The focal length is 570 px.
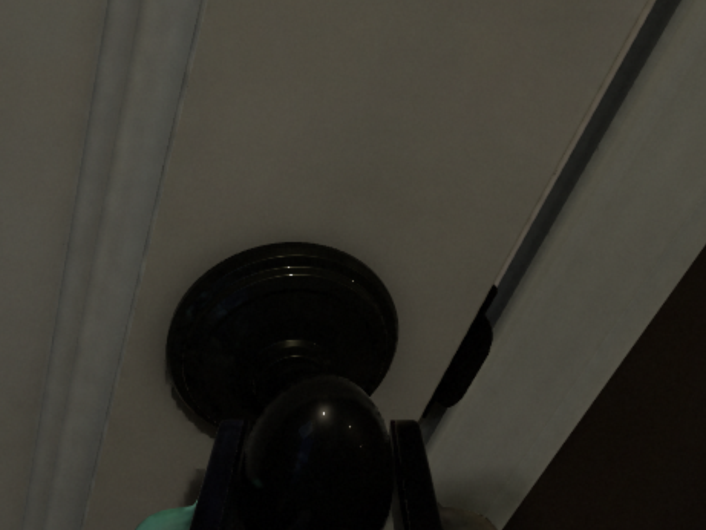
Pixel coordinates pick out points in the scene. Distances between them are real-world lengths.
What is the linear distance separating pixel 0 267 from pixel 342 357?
9.5cm

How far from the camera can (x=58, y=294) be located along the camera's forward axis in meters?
0.16

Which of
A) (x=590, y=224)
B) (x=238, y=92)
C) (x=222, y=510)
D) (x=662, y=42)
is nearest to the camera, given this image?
(x=222, y=510)

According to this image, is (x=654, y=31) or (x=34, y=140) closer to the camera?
(x=34, y=140)

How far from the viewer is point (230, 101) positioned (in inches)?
5.25

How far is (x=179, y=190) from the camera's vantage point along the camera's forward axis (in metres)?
0.14

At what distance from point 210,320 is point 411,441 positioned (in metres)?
0.06

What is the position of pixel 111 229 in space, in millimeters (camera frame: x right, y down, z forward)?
(-62, -9, 145)

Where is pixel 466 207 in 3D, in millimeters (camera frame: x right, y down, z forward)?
(32, -16, 162)

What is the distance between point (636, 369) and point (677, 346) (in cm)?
1.9

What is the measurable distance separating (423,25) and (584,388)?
0.469ft

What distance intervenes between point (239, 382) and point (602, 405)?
0.529 ft

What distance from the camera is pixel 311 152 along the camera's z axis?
144 millimetres

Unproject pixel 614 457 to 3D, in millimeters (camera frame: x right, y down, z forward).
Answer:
(120, 88, 260)

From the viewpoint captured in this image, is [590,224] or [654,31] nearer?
[654,31]

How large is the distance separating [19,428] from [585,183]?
0.624ft

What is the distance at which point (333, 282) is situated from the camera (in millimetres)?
154

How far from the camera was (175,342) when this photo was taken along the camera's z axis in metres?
0.15

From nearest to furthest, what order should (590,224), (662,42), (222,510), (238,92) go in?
1. (222,510)
2. (238,92)
3. (662,42)
4. (590,224)

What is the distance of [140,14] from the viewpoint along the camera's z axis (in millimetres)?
127

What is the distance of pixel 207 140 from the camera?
0.14m

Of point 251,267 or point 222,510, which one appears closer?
point 222,510

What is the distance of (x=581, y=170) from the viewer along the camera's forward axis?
172 millimetres
